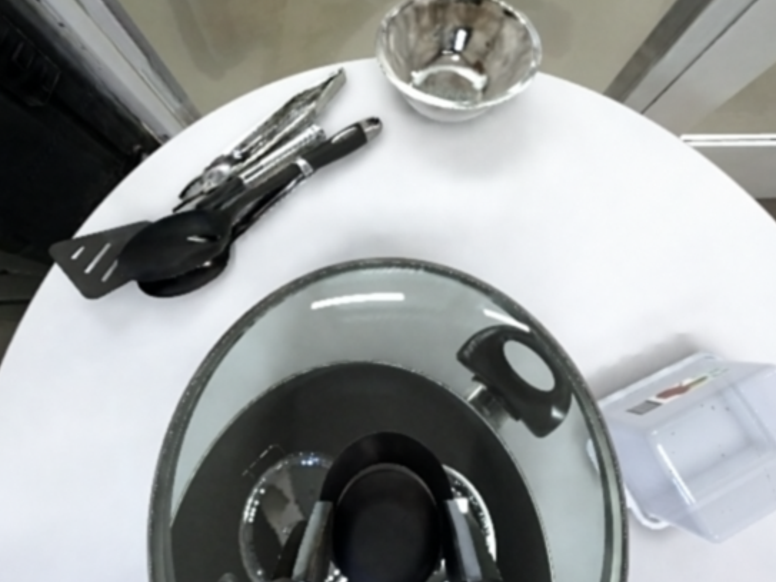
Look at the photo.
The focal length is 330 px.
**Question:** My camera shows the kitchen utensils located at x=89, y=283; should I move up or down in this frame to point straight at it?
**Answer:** up

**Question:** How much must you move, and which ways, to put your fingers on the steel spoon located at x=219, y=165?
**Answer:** left 20.6 cm; up 23.8 cm; forward 24.9 cm

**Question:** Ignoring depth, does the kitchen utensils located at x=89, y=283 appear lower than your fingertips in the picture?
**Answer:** no

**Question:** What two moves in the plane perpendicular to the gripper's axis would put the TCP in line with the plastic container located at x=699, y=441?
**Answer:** right 23.5 cm; down 2.1 cm

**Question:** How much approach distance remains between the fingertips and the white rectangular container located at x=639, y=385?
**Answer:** approximately 17.6 cm

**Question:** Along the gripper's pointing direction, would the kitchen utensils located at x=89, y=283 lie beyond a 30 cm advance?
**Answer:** no

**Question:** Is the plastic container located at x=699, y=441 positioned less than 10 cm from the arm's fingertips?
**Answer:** no

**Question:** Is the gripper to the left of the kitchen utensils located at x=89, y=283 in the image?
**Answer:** no

